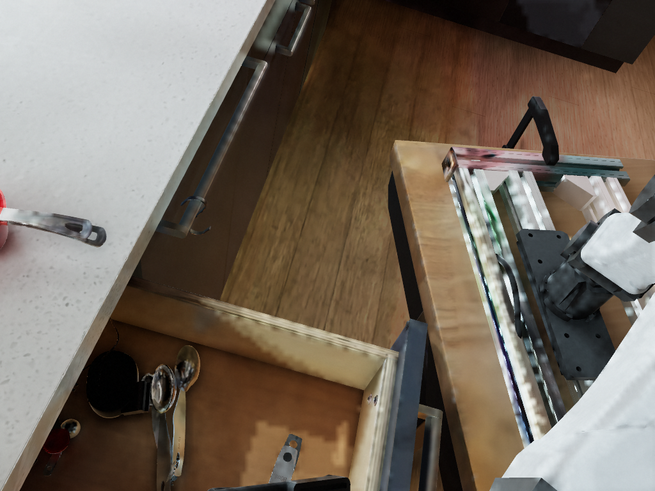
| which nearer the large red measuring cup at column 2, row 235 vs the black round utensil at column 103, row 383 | the large red measuring cup |
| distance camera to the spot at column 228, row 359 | 638 millimeters |
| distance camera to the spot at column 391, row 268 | 1712 millimeters |
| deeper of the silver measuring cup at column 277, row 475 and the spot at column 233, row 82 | the spot at column 233, row 82 |
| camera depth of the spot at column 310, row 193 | 1822 millimeters |
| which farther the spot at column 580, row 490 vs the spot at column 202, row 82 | the spot at column 202, row 82 |
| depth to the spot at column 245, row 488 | 310 millimeters |
